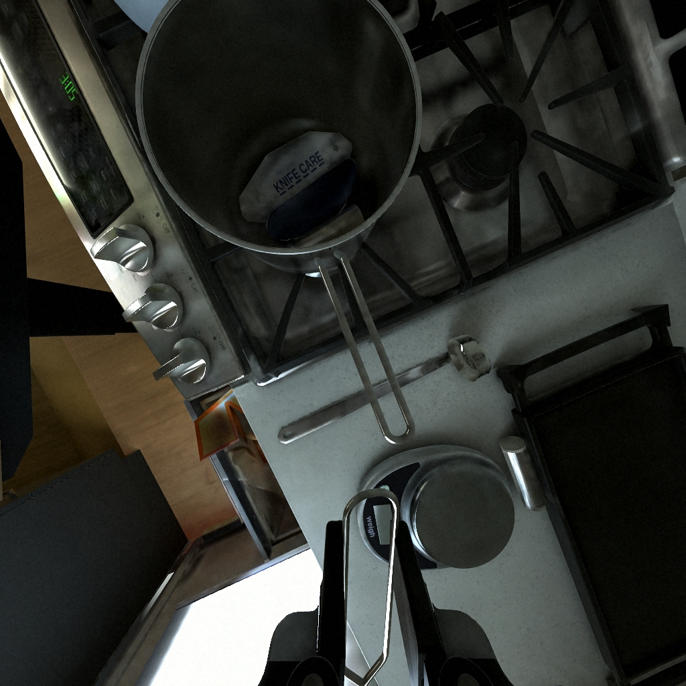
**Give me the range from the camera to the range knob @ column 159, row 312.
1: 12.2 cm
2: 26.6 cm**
2

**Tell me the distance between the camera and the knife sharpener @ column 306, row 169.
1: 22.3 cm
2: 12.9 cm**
1

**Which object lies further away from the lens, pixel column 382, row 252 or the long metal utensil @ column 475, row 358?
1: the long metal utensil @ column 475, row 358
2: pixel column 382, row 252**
2

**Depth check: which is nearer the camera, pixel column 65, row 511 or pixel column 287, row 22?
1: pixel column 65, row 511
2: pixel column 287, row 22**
2

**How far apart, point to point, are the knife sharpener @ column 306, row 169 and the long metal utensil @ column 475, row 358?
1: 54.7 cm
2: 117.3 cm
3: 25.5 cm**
3

